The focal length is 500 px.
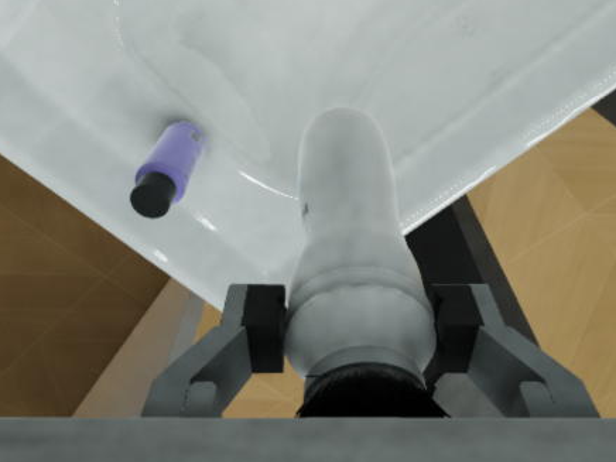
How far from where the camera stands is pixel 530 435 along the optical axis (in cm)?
8.5

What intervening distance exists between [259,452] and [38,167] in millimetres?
462

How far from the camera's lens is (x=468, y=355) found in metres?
0.12

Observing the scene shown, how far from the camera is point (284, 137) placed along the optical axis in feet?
1.75

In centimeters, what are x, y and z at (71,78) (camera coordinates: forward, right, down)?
(46.1, -21.5, -13.9)

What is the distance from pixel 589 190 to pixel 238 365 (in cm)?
144.7

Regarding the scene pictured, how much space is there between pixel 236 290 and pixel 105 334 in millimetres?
1708

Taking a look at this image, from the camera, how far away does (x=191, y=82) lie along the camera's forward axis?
484mm

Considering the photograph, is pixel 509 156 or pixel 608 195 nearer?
pixel 509 156

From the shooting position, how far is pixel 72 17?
1.419ft

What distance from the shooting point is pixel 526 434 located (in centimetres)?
8.5

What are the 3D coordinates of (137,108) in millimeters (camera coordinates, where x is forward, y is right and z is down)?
(473, -159, -115)

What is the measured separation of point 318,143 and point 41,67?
380 millimetres

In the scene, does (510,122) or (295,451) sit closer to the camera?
(295,451)

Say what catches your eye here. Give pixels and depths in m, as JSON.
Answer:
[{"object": "purple shampoo bottle", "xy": [173, 157], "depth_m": 0.415}, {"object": "white facial cleanser", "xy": [339, 274], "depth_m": 0.121}]

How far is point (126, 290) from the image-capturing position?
1570 millimetres

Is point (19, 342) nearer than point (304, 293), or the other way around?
point (304, 293)

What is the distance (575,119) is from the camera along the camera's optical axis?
1.22 meters
